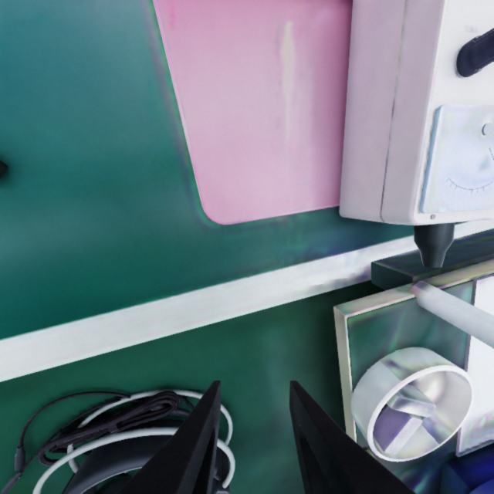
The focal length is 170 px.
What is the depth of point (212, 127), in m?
0.139
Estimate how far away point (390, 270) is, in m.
0.167
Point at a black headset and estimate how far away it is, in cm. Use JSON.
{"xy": [128, 425], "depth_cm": 17.8}
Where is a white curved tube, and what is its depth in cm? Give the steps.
Position in the image: (461, 316)
Edge pixels: (449, 322), (462, 300)
Apparent size = √((462 - 449)² + (322 - 300)²) = 26 px
Physical size ≈ 1.7 cm
Distance from the camera = focal length · physical size / apparent size = 170 · 1.7 / 26 = 11.1 cm
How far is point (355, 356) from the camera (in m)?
0.135
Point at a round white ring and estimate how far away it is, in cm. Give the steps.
Position in the image: (414, 363)
Edge pixels: (360, 431), (464, 371)
Apparent size = √((464 - 360)² + (431 - 371)²) = 120 px
Physical size ≈ 8.9 cm
Distance from the camera = focal length · physical size / apparent size = 170 · 8.9 / 120 = 12.6 cm
